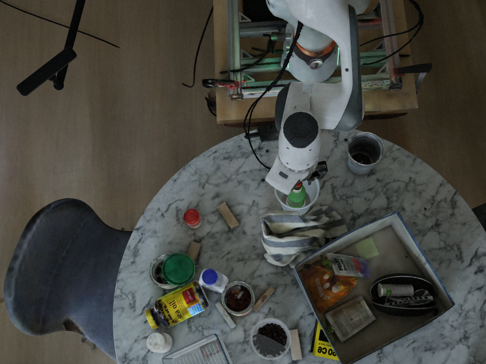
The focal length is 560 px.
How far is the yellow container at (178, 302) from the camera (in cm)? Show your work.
Actual size ≈ 14.8 cm
Edge pixels: (153, 318), (204, 292)
Size in the image = √((204 − 153)² + (318 − 292)²) = 57 px
Distance from the camera = focal length × actual size / size in the image = 560 × 14.8 / 57 = 145.4 cm
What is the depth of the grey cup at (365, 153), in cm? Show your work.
Actual size ≈ 9.6 cm
Edge pixels: (349, 138), (375, 163)
Size in the image = √((375 − 349)² + (163 − 138)²) = 36 px
Distance from the camera = focal length × actual size / size in the image = 560 × 9.6 / 36 = 149.3 cm
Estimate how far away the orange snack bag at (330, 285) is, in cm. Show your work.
Actual size ≈ 11.1 cm
Edge pixels: (314, 264), (340, 298)
Size in the image = √((340 − 314)² + (298 − 264)²) = 43 px
Distance from the camera = focal length × actual size / size in the image = 560 × 11.1 / 43 = 144.6 cm
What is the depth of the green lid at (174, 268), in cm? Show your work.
Actual size ≈ 8.7 cm
Edge pixels: (161, 268), (195, 268)
Size in the image = 195 − 161 = 34 px
Distance from the camera = focal length × actual size / size in the image = 560 × 8.7 / 34 = 143.3 cm
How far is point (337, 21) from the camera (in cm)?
105.3
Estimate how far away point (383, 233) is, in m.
1.533
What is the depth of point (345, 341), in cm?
145.8
